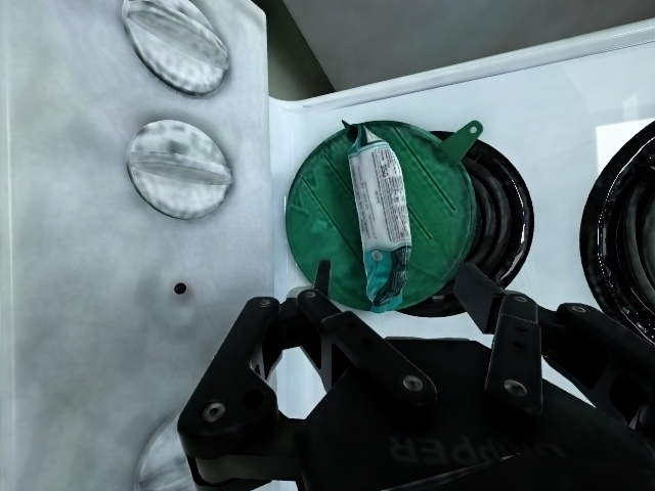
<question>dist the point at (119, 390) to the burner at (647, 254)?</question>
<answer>around 37.3cm</answer>
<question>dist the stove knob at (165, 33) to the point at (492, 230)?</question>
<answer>around 27.8cm</answer>
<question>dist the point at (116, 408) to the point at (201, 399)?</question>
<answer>around 9.3cm</answer>
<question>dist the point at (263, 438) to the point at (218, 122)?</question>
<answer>around 17.1cm</answer>
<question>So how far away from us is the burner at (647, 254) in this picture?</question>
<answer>around 22.3cm</answer>
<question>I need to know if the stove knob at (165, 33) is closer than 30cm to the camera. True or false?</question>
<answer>true</answer>
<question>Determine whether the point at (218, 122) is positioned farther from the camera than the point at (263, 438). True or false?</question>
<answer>true</answer>
